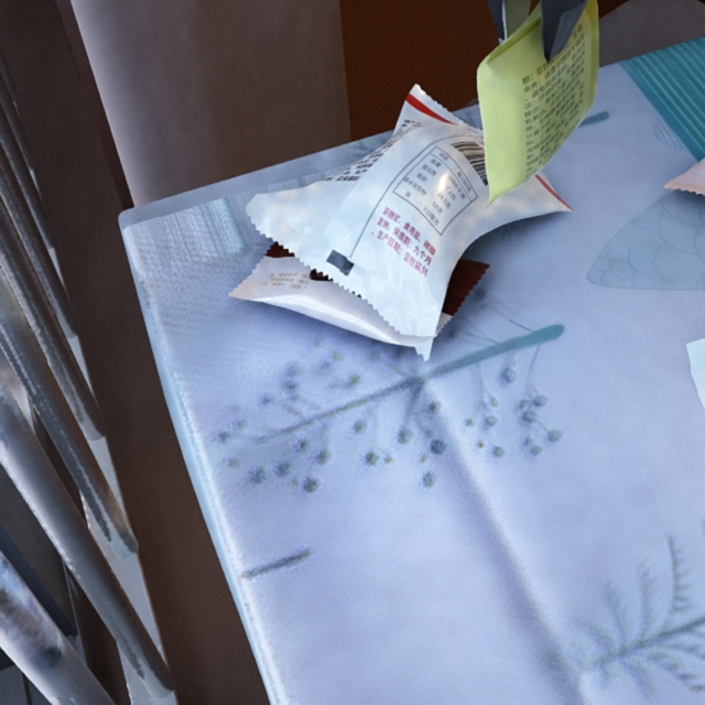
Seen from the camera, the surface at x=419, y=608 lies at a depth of 13 in.
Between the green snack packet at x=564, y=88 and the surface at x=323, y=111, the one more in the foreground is the green snack packet at x=564, y=88.
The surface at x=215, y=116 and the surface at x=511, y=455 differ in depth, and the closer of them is the surface at x=511, y=455.
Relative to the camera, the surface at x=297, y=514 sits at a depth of 14 in.
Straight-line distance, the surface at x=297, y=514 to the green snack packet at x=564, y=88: 6 in.
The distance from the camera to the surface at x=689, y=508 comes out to 14 in.
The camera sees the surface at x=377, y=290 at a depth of 15 in.
